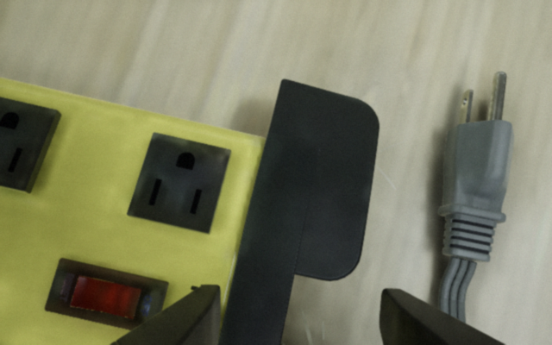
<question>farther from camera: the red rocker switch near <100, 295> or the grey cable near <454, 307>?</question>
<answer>the grey cable</answer>
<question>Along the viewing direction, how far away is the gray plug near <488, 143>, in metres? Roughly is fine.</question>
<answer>around 0.16m</answer>
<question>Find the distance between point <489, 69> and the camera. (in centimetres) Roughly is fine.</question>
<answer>around 19cm</answer>
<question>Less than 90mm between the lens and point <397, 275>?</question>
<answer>no</answer>
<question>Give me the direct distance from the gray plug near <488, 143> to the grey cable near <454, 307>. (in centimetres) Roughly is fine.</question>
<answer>around 6cm</answer>
